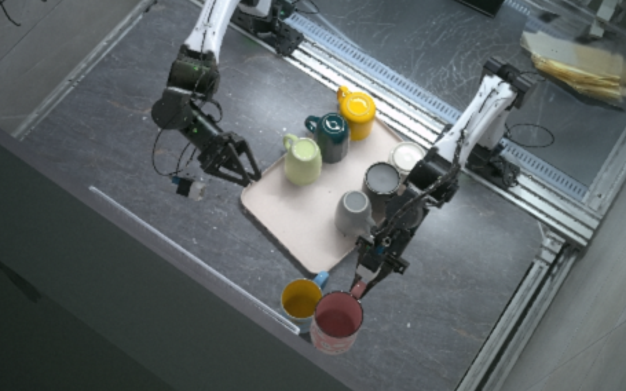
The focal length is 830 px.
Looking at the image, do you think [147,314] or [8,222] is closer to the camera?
[147,314]

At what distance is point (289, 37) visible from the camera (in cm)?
203.3

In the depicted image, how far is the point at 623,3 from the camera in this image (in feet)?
6.962

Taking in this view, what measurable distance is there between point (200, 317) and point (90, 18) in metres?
1.259

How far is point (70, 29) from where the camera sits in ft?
6.381

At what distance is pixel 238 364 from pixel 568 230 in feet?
3.569

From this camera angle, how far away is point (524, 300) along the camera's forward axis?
5.927 ft

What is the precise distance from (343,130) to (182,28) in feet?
1.718

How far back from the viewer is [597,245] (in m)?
1.747

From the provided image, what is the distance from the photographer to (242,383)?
113.2 cm

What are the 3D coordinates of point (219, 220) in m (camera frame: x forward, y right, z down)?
(1.841, -0.207, 0.056)

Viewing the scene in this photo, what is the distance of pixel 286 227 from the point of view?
183.5 centimetres

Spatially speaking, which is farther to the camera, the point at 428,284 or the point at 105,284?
the point at 428,284

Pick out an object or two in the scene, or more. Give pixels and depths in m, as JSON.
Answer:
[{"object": "yellowish packaging", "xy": [571, 50], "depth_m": 2.029}, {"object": "yellow mug", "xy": [358, 120], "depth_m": 1.847}, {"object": "dark teal mug", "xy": [333, 127], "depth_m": 1.817}, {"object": "grey mug", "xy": [352, 203], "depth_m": 1.754}, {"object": "pink mug", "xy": [346, 320], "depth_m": 1.566}, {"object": "light green mug", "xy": [300, 165], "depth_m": 1.799}]

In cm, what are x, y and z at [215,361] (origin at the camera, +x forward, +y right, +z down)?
(112.5, -13.2, 22.4)

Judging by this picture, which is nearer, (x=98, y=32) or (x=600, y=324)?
(x=600, y=324)

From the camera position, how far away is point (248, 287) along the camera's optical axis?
178.0 cm
